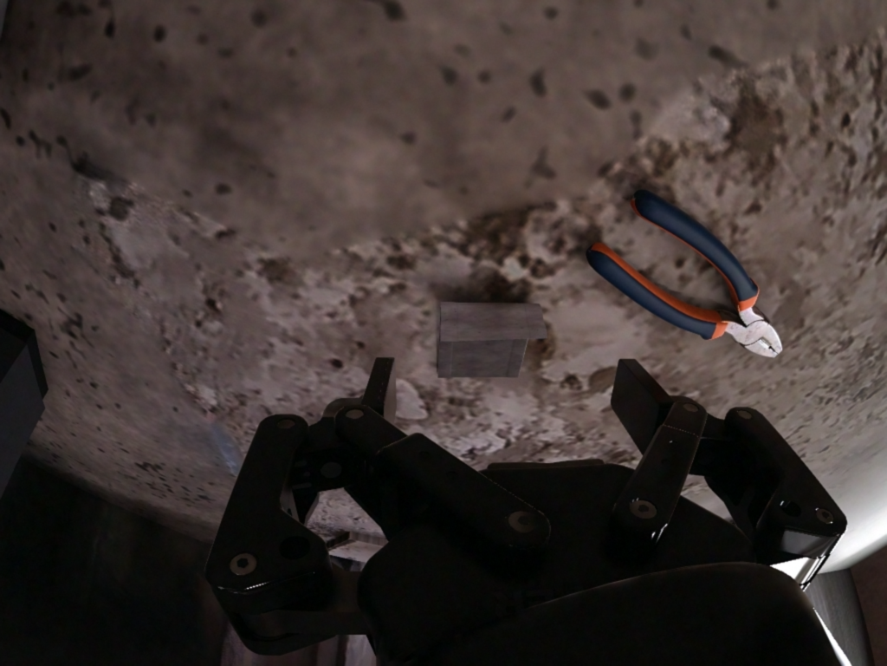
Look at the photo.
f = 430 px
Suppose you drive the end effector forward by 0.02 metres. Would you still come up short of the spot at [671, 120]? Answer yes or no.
Yes

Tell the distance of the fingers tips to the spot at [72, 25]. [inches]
About 10.7 inches

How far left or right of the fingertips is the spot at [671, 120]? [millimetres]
Right: 82 millimetres

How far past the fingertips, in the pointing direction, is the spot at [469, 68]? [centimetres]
About 3.0 centimetres

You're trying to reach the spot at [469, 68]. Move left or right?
Left

